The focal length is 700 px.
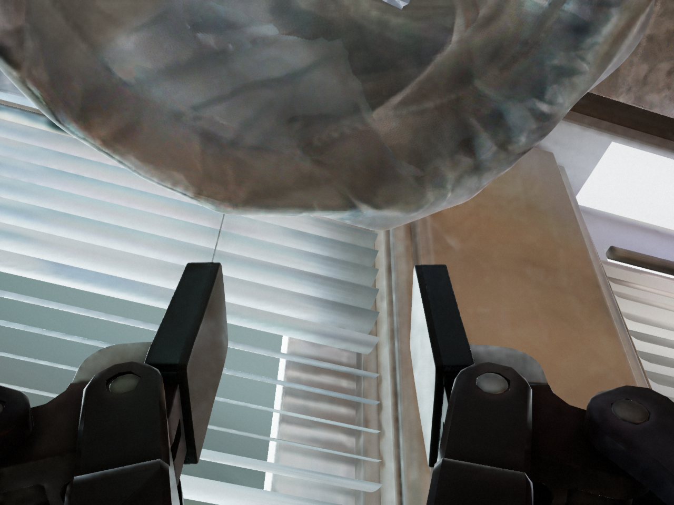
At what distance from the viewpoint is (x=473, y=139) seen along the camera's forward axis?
25.9 cm

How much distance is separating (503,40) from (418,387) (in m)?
0.181

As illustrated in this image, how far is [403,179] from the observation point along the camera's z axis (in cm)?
27.1

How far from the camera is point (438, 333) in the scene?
0.120 meters

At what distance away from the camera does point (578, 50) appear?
0.231 meters

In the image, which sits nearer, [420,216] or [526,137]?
[526,137]

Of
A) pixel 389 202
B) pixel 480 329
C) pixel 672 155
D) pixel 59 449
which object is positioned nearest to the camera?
pixel 59 449

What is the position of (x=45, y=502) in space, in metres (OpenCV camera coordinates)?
(-0.043, 0.037, 0.104)

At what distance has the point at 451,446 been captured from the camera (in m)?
0.091

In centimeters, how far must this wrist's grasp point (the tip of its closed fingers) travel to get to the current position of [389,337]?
27.6

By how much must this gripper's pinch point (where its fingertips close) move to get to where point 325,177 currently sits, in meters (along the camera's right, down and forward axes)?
(0.000, -0.041, 0.131)

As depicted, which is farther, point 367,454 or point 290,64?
point 367,454

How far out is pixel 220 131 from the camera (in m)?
0.294

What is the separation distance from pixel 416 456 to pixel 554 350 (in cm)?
13.0

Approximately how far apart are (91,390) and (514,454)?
0.197 ft

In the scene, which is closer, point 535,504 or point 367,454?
point 535,504

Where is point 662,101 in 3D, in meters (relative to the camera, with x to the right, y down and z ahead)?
(0.249, -0.116, 0.533)

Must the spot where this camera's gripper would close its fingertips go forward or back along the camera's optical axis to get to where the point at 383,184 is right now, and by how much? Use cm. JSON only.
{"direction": "forward", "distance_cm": 12.3}

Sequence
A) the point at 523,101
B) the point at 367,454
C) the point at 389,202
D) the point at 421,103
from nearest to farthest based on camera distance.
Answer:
the point at 523,101, the point at 389,202, the point at 421,103, the point at 367,454

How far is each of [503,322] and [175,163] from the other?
0.250m

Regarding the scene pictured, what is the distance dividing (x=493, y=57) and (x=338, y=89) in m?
0.063

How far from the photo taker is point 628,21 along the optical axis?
0.726 ft

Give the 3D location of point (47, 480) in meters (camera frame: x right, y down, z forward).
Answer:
(-0.041, 0.033, 0.100)

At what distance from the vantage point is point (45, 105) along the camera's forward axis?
24.6cm

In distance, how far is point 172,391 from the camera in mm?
111

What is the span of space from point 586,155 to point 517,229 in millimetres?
155

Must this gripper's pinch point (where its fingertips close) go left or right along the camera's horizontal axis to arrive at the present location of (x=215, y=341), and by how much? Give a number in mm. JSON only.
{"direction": "left", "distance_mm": 19}
